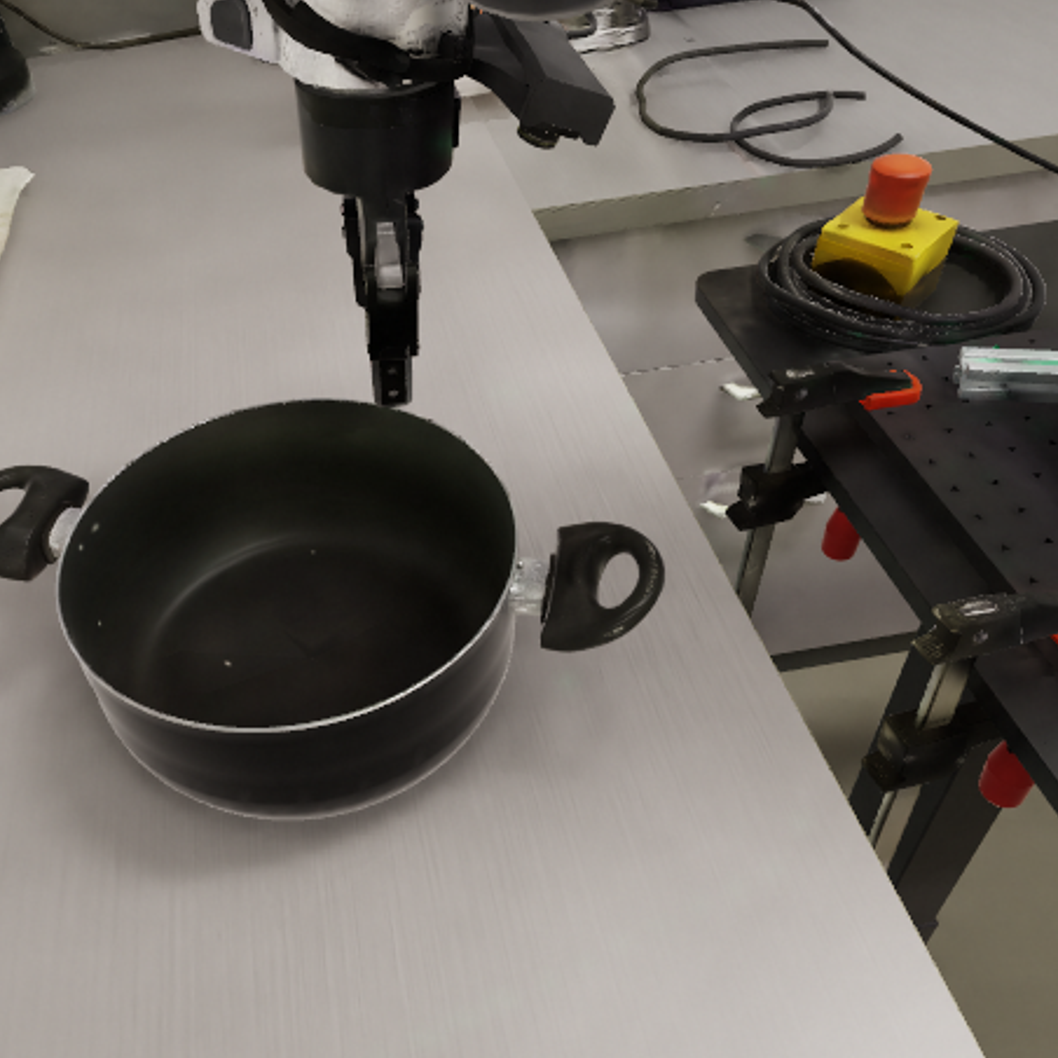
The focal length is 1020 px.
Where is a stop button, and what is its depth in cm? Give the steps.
Pixel: (909, 249)
Endpoints: (845, 209), (949, 246)
Size in pixels = sqrt((949 - 845)**2 + (246 - 209)**2) = 110 px
True size ~ 7.7 cm
Depth = focal length * true size / size in pixels = 1020 * 7.7 / 110 = 71.4 cm
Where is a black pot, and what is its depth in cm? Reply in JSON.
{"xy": [272, 661], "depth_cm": 60.4}
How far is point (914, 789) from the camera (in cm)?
57.8
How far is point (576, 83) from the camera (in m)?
0.434
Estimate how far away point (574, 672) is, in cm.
58.4
